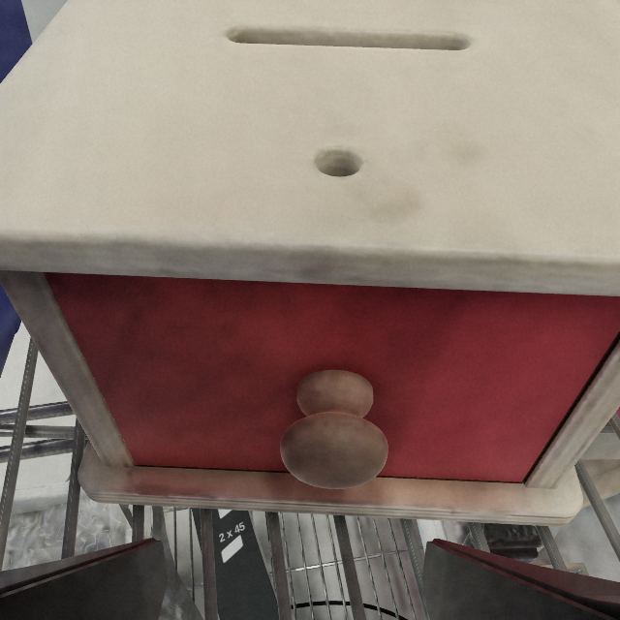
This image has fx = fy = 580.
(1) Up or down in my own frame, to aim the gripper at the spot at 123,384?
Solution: up
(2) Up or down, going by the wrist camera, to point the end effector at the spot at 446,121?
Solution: up
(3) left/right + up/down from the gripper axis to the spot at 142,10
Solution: 40mm to the left, 100mm up
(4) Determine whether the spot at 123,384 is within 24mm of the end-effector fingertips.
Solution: nope
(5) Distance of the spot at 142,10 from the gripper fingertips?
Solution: approx. 138mm
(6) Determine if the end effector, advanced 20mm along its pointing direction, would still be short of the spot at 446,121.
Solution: yep
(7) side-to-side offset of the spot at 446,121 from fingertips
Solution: 30mm to the right
